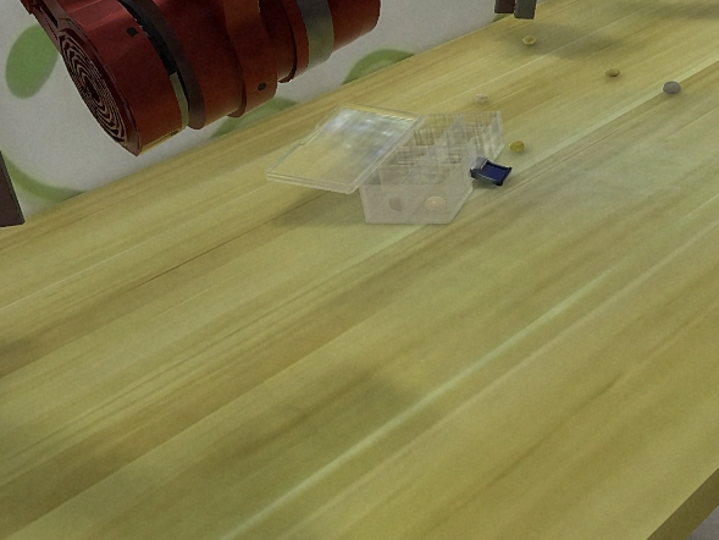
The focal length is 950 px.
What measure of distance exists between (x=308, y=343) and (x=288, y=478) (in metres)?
0.11

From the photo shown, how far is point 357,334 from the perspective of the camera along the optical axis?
20.60 inches

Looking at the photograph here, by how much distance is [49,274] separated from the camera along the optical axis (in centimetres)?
67.9

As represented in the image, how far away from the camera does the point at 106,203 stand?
787 mm

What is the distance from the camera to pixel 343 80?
38.24 inches

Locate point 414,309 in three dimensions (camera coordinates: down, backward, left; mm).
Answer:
(22, -535, -31)

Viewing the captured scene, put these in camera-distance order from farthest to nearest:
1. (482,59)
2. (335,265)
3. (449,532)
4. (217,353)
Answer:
(482,59) > (335,265) > (217,353) > (449,532)

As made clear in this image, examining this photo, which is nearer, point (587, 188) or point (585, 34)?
point (587, 188)

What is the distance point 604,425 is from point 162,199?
18.17 inches

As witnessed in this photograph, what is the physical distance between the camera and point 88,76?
374 mm

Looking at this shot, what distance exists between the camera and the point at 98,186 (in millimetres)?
831

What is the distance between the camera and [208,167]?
2.686ft

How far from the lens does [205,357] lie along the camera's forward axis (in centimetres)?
53.3

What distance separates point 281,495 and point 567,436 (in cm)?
12.6

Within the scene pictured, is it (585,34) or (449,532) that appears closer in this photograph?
(449,532)

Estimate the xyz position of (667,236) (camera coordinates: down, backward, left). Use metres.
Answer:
(-0.020, -0.553, -0.181)

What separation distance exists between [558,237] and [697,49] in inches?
15.05
